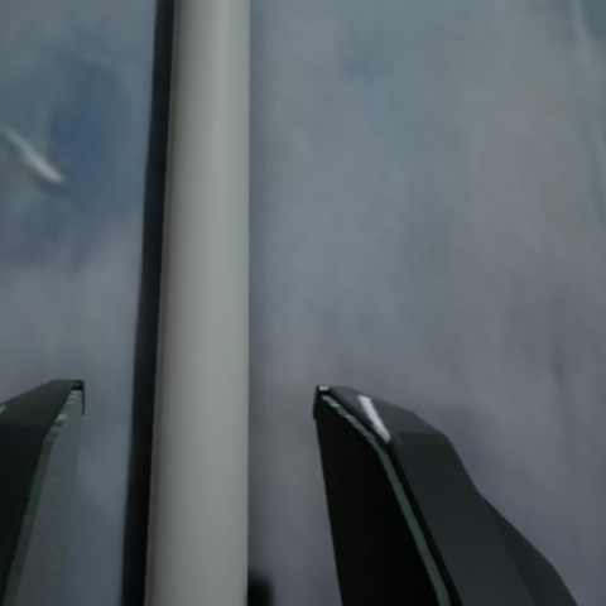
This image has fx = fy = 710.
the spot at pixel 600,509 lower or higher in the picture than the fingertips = lower
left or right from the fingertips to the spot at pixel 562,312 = right
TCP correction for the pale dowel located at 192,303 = 0.1 centimeters left, 0.9 centimeters up
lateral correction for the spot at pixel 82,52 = 2.4 centimeters left
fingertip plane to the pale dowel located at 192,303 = 1.6 centimeters
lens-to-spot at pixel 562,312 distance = 14.0 centimeters
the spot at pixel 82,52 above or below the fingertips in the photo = above
